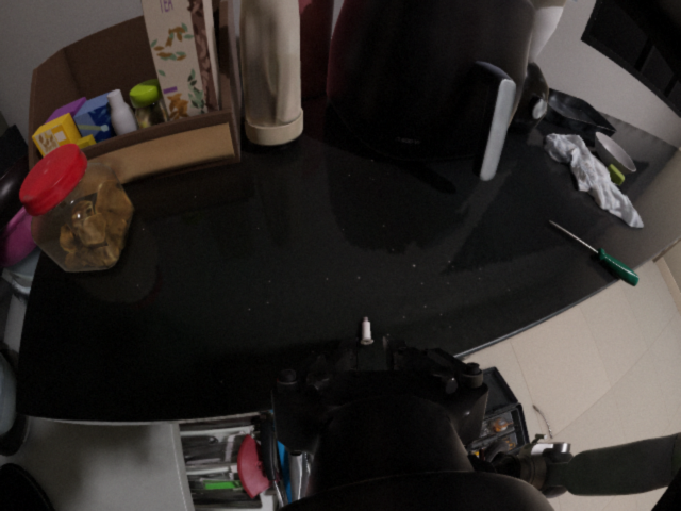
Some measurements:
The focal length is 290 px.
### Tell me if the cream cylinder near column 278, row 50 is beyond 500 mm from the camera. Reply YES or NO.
NO

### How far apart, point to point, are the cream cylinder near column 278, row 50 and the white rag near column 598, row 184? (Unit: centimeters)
About 56.8 cm.

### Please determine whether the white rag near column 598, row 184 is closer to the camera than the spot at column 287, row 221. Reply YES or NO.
NO

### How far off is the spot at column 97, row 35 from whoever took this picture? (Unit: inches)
I'd say 10.1 in.

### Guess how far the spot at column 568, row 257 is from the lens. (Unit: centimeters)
I'd say 31.7 cm.

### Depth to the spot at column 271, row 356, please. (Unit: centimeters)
The depth is 23.0 cm.

